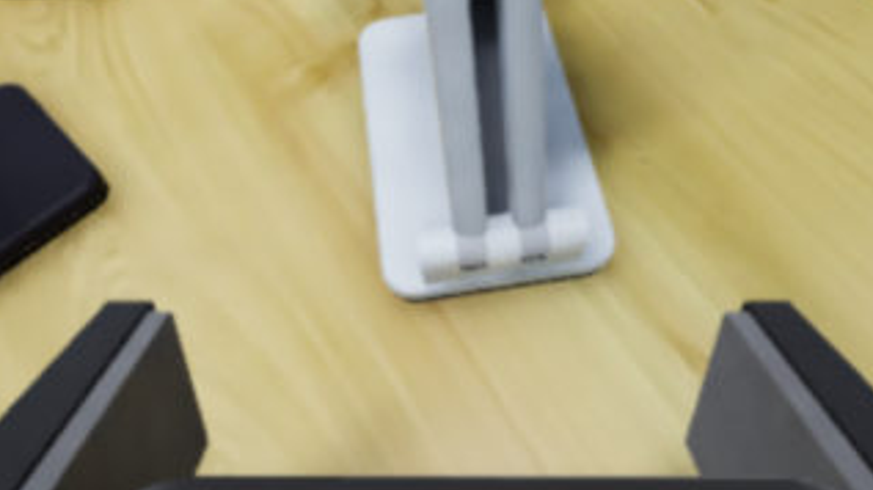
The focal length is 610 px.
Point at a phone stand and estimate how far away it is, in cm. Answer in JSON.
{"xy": [453, 141], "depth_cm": 13.8}
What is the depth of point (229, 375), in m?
0.168
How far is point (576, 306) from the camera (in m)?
0.169
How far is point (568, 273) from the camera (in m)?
0.168
